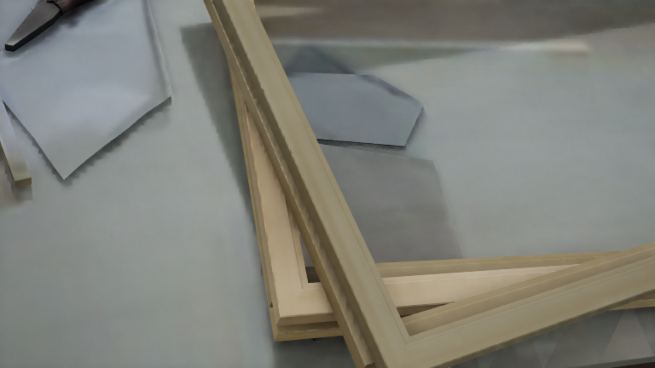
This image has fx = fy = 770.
From where the camera sits, does the surface at (283,7) lie nearer than the surface at (363,188)? (yes/no) -> No.
camera to the pliers @ (54,12) distance pls
(in centimetres) Round it. -> 62 cm.
Tell me the distance from the viewpoint to the surface at (603,227). (in centimetres) Round it. -> 65 cm.
What's the z-distance of the surface at (538,242) from the camera (centimetres)? Round it. -> 63 cm.
